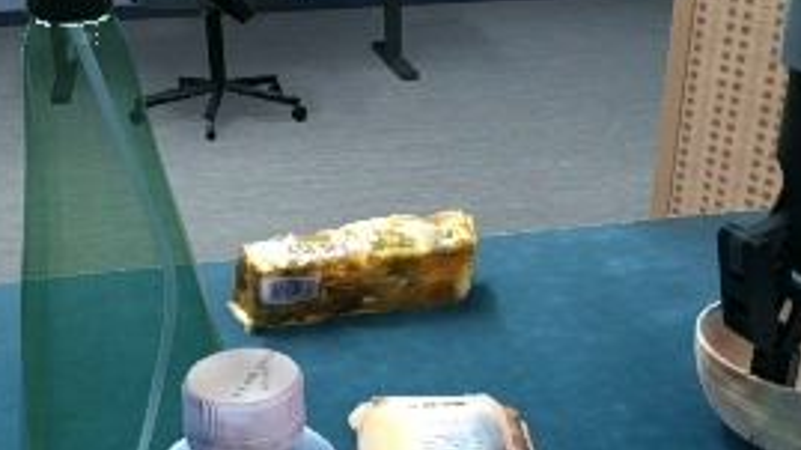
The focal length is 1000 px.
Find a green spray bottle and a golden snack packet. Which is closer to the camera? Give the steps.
Green spray bottle: at (117, 284), depth ≈ 35.8 cm
Golden snack packet: at (394, 281), depth ≈ 66.2 cm
Depths: 35.8 < 66.2
Closer to the camera: green spray bottle
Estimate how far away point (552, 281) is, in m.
0.722
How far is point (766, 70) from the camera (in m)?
1.182
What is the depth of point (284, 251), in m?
0.661
